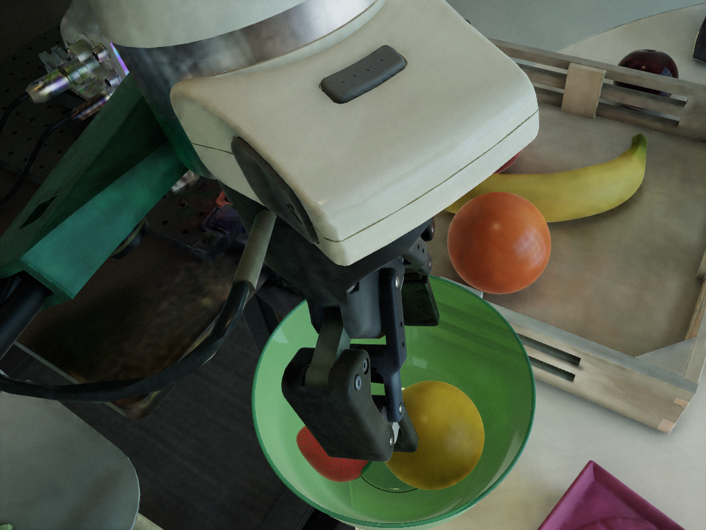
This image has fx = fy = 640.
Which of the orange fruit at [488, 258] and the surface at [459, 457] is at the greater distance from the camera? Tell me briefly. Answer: The orange fruit at [488, 258] lies farther out.
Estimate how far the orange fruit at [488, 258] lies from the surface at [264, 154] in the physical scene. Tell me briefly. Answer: Estimated: 299 millimetres.
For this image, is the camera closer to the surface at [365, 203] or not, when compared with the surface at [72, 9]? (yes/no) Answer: Yes.
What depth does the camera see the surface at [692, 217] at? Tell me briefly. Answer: Looks like 496 millimetres.
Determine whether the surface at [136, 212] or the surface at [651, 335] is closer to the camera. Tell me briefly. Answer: The surface at [136, 212] is nearer.
